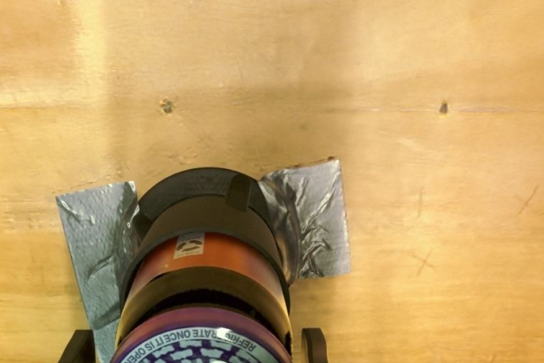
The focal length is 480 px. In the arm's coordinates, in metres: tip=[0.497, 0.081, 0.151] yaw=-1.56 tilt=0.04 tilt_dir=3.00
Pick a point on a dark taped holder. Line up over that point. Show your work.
Dark taped holder: at (198, 198)
Spot straight below the gripper: (204, 265)
Error right in the picture ≈ -0.003 m
Error up in the picture ≈ 0.043 m
Picture right, in the arm's axes = (cos(yaw), sin(yaw)) = (cos(-1.56), sin(-1.56)) = (0.011, -1.000)
Picture up, in the arm's axes = (-sin(yaw), cos(yaw)) = (1.000, 0.011)
Move = error right × picture right + error up × picture up = -0.003 × (0.011, -1.000) + 0.043 × (1.000, 0.011) = (0.043, 0.003) m
Goal = tip + move = (0.497, 0.081) + (0.043, 0.003) = (0.540, 0.084) m
Length of the move = √(0.043² + 0.003²) = 0.043 m
Already lined up (within 0.02 m)? 0.043 ≥ 0.02, so no
